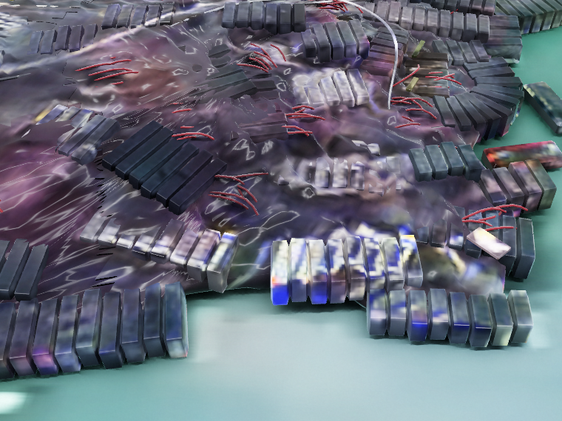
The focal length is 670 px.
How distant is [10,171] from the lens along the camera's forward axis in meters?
0.19

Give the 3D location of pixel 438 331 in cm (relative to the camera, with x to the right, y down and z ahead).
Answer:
(4.0, 3.1, 17.0)

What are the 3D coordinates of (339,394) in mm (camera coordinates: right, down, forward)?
(15, 45, 165)

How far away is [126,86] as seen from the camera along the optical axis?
0.704 ft

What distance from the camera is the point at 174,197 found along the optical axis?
187 mm

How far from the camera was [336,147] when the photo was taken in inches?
8.14

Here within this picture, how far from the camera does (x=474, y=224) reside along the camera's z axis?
0.618ft

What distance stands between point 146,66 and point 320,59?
59 millimetres

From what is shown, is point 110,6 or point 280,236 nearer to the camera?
point 280,236

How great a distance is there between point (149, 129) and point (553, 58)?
168 mm

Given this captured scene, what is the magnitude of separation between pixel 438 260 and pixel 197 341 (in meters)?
0.07

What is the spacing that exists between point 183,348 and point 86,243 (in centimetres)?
4.1

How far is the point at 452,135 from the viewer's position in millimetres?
214

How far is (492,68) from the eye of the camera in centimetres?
24.2

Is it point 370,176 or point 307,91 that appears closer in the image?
point 370,176

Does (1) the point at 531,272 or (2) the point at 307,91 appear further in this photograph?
(2) the point at 307,91

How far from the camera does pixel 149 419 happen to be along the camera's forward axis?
6.40 inches

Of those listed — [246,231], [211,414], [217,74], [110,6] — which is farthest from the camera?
[110,6]

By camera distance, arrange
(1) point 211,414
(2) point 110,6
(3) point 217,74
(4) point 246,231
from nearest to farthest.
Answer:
(1) point 211,414
(4) point 246,231
(3) point 217,74
(2) point 110,6

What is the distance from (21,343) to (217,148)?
0.08 metres

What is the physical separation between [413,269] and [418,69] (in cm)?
8.7

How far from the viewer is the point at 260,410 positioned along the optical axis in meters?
0.16

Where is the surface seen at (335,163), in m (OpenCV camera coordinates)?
(0.017, -0.014, 0.203)
